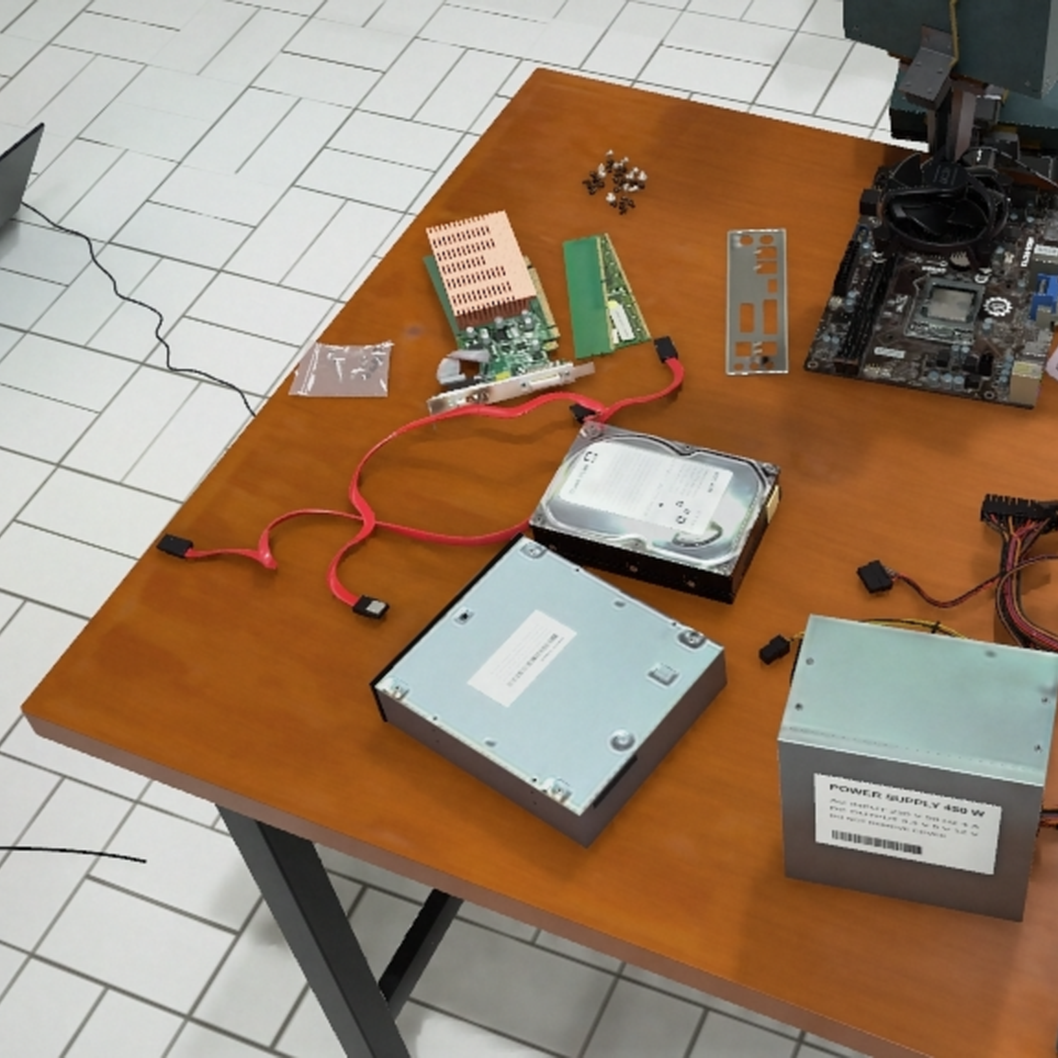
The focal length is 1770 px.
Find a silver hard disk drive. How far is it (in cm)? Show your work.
Location: (603, 495)
Opposite edges: (551, 481), (761, 537)
Span in pixels = √((761 − 551)² + (537 − 481)²) = 217 px
Physical span ≈ 15.0 cm
Depth = focal length × physical span / span in pixels = 1770 × 15.0 / 217 = 122.4 cm
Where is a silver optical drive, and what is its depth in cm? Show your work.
Location: (581, 680)
Opposite edges: (440, 611), (666, 754)
Span in pixels = √((666 − 440)² + (754 − 611)²) = 267 px
Physical span ≈ 17.5 cm
Depth = focal length × physical span / span in pixels = 1770 × 17.5 / 267 = 116.0 cm
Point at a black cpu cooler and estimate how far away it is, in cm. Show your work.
Location: (928, 210)
Opposite edges: (880, 196), (1003, 225)
Span in pixels = √((1003 − 880)² + (225 − 196)²) = 126 px
Physical span ≈ 8.9 cm
Depth = focal length × physical span / span in pixels = 1770 × 8.9 / 126 = 125.0 cm
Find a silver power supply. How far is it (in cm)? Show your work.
Location: (895, 776)
Opposite edges: (776, 746), (1044, 788)
Span in pixels = √((1044 − 776)² + (788 − 746)²) = 271 px
Physical span ≈ 14.0 cm
Depth = focal length × physical span / span in pixels = 1770 × 14.0 / 271 = 91.4 cm
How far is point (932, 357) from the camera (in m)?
1.31
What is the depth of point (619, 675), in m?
1.10
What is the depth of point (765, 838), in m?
1.06
